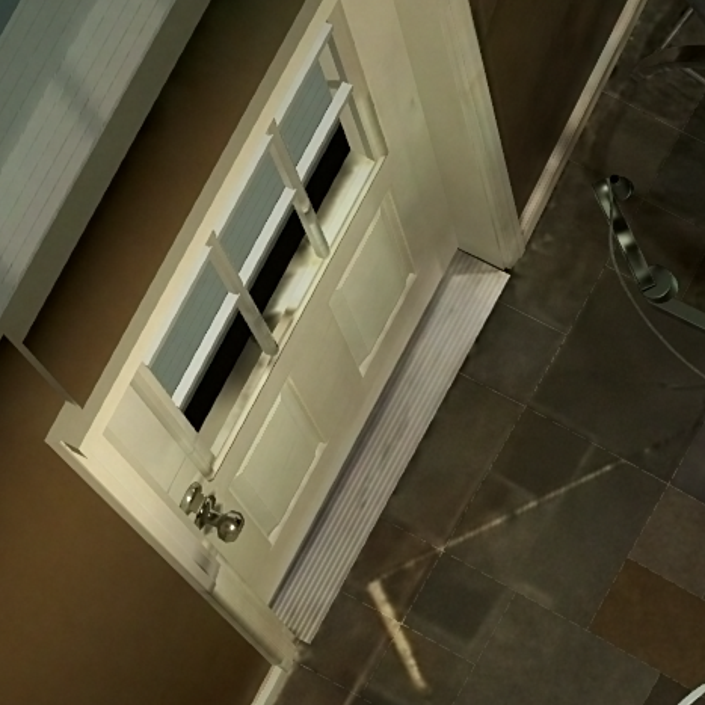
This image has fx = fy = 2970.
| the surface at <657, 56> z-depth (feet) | 18.2 |
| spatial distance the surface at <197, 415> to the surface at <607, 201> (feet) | 4.6 |
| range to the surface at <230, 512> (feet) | 15.5 |
